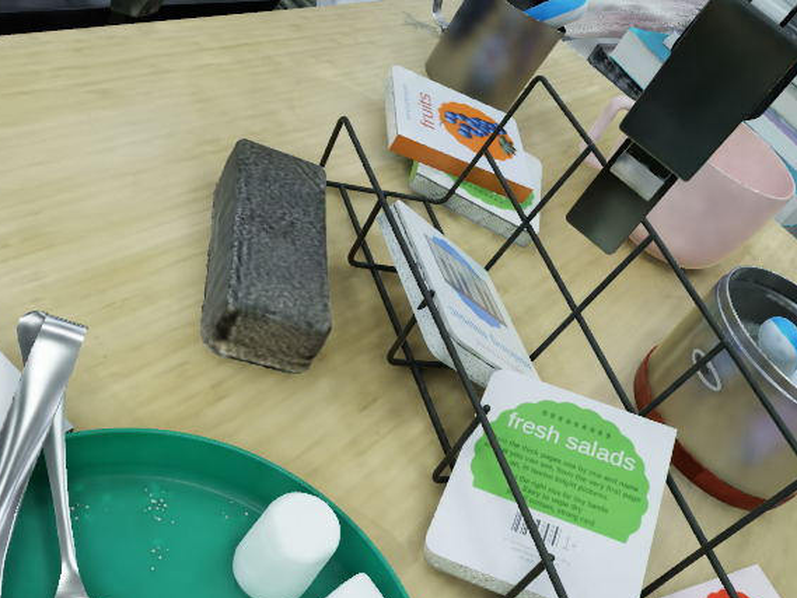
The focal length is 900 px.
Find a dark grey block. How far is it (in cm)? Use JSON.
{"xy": [264, 293], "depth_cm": 38.9}
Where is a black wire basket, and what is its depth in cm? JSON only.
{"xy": [523, 507], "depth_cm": 34.3}
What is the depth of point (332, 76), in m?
0.616
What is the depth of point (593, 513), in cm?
37.9
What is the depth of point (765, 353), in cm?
45.9
